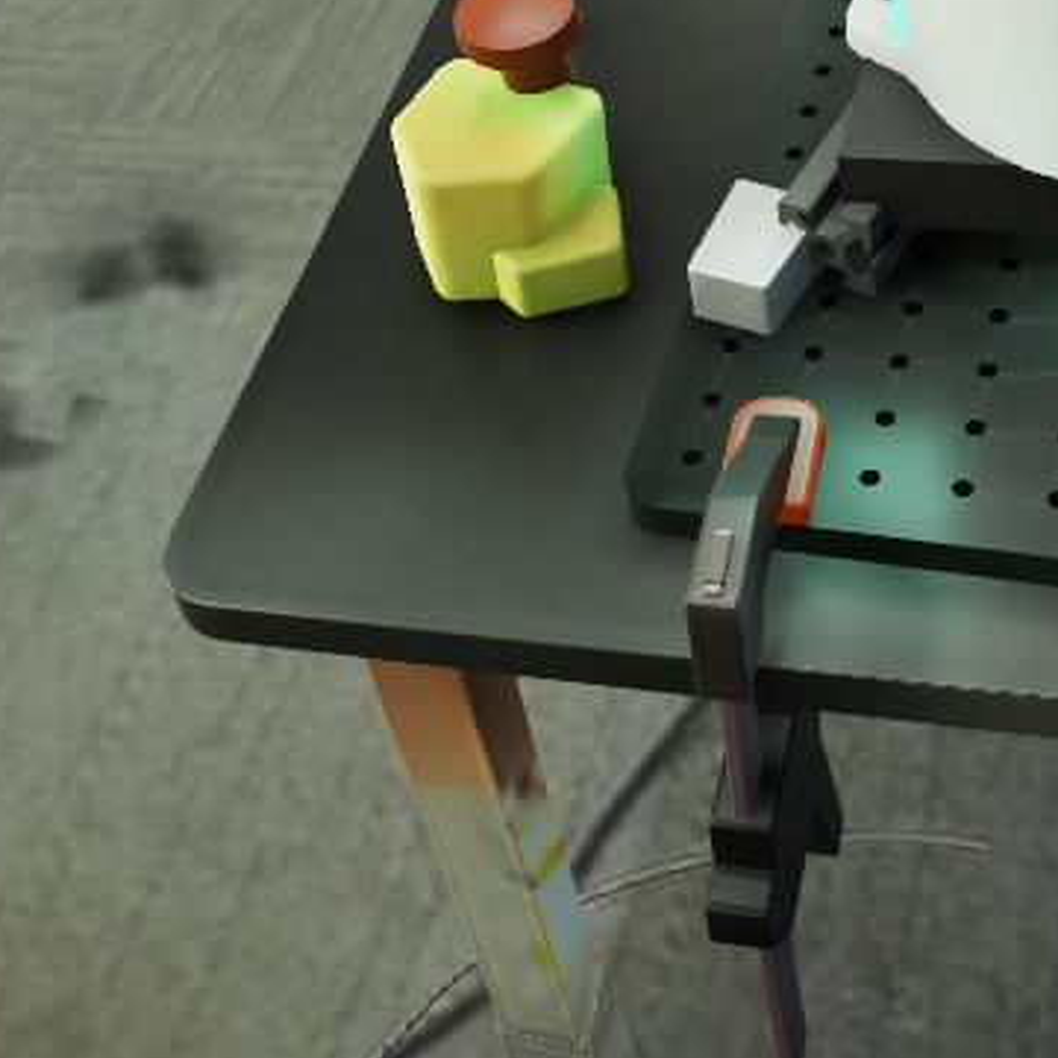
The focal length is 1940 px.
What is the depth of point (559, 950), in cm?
81.6
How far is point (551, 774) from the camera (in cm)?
153.3
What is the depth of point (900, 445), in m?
0.570
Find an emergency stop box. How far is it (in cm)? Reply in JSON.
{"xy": [512, 107], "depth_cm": 65.2}
